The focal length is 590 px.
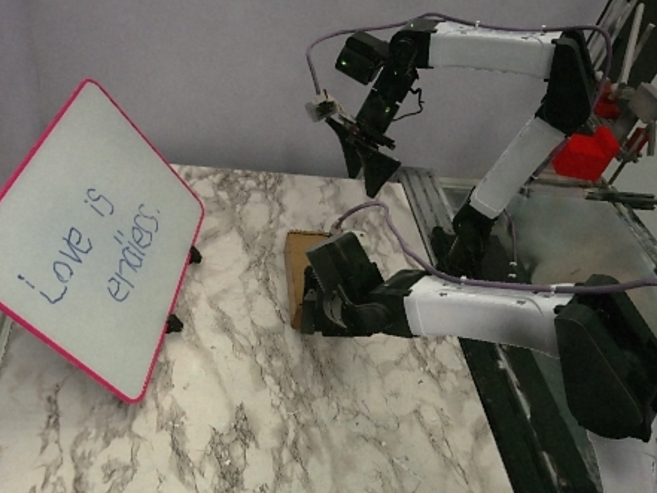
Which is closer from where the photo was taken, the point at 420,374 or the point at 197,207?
the point at 420,374

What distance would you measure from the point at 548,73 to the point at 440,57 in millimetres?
158

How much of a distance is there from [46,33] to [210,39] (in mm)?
279

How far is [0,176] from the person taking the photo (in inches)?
34.73

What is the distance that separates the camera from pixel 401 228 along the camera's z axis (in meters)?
1.203

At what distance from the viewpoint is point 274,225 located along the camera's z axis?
1.126 m

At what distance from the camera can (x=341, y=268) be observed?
2.394 ft

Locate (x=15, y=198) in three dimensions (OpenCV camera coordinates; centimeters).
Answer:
(-38.0, -5.8, 70.5)

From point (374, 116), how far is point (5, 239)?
0.580m

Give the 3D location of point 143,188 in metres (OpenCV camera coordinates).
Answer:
(-0.295, -0.093, 0.931)

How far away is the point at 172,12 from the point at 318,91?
0.318 meters

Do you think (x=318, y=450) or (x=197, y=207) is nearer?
(x=318, y=450)

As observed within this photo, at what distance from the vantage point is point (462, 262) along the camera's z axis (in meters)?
1.091

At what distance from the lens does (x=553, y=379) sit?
3.265 feet

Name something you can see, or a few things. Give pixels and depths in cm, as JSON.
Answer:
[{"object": "white board", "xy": [93, 180], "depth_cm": 83.4}]

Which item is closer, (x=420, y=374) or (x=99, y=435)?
(x=99, y=435)

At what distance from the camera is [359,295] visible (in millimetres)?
721

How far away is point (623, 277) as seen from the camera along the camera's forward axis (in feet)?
4.064
